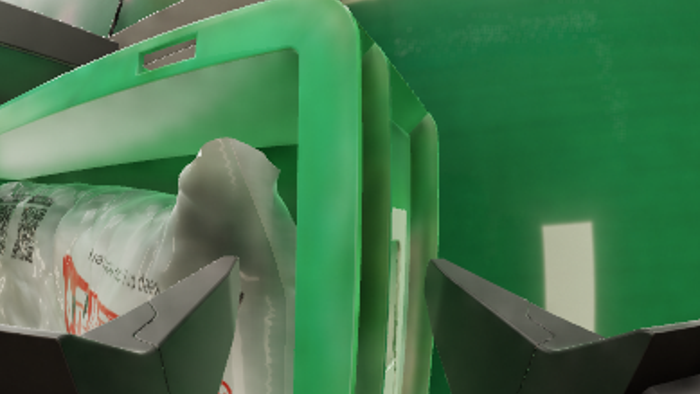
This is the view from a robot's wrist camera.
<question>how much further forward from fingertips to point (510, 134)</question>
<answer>I'd say 0.192 m.</answer>
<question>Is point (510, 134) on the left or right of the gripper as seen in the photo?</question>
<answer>Looks like right.</answer>
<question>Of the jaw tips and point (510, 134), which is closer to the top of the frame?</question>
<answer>Point (510, 134) is nearer the top of the frame than the jaw tips.</answer>
